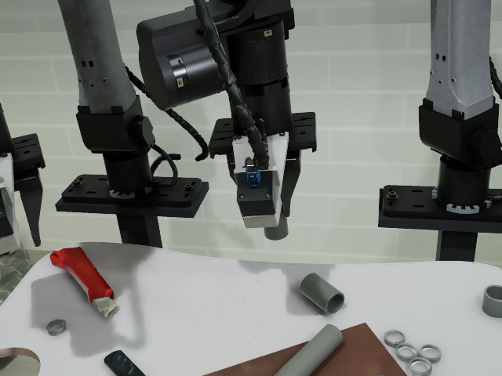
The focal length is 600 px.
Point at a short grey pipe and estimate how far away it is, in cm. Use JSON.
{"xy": [325, 292], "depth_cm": 61.7}
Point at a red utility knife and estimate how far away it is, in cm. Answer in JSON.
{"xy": [74, 261], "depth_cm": 71.5}
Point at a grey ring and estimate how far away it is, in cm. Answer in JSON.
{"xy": [48, 327], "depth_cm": 62.8}
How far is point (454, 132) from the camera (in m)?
0.686
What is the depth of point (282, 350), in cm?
58.2
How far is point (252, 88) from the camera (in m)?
0.536
